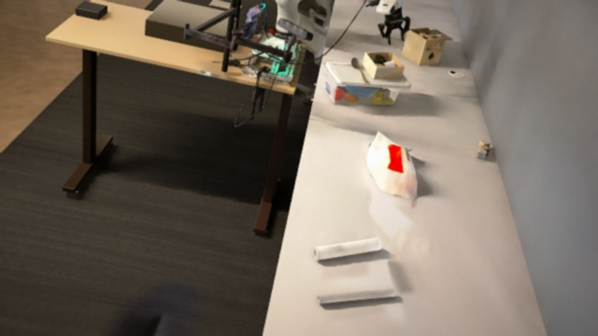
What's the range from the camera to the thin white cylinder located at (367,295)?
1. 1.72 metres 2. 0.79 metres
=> 1. 1.72 metres
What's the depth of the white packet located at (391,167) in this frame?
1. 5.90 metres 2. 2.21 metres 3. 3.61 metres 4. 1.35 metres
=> 2. 2.21 metres
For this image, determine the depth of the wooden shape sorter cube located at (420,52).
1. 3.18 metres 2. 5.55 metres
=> 1. 3.18 metres
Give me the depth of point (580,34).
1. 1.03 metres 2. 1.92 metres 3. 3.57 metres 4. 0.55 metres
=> 2. 1.92 metres
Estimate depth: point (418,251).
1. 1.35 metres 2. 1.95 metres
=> 2. 1.95 metres
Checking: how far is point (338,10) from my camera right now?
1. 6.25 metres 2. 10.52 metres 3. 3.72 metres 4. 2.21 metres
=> 3. 3.72 metres
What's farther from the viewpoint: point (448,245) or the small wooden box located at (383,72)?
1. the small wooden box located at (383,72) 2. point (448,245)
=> 1. the small wooden box located at (383,72)
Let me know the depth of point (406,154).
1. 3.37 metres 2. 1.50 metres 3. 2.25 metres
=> 3. 2.25 metres
